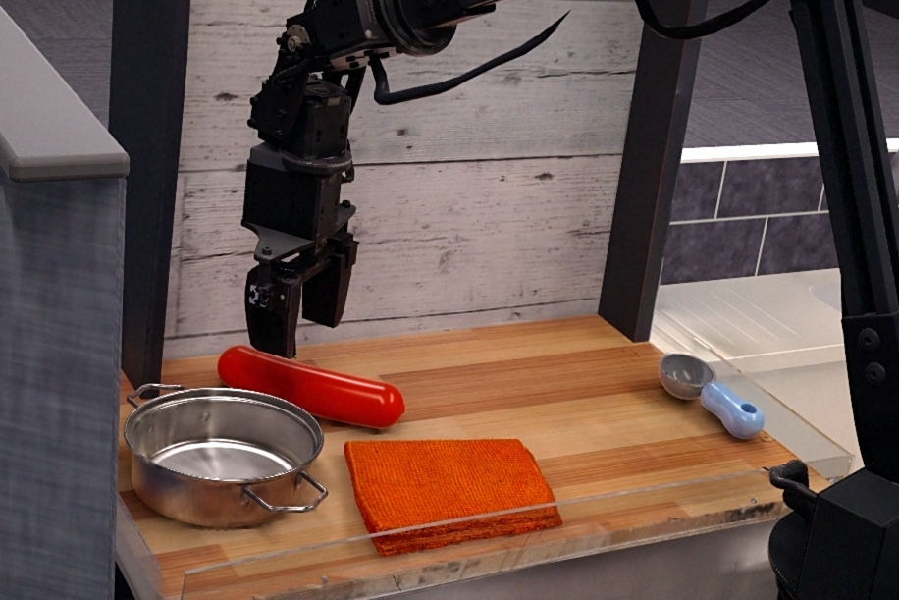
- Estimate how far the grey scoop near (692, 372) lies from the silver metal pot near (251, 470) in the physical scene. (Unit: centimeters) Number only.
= 30.6
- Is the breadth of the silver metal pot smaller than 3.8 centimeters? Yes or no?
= No.
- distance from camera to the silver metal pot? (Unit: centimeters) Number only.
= 84.5
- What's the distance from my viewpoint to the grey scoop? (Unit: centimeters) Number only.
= 100.8
